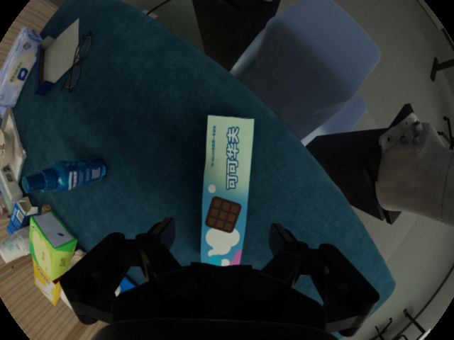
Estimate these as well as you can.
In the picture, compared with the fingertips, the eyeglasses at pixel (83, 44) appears higher.
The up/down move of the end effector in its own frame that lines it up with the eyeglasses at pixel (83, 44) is 30.4 cm up.
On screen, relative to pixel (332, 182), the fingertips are lower.
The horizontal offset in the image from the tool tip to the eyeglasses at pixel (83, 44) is 29.3 cm to the left.
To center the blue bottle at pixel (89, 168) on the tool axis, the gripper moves 19.7 cm to the left and 4.8 cm up.
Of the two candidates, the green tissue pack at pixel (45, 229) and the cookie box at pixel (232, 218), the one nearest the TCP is the cookie box.
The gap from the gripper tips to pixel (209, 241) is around 7.9 cm.
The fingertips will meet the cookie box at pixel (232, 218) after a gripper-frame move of 1.1 cm to the right, 1.3 cm down and 6.2 cm forward.
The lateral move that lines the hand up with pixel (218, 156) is 0.5 cm to the left.
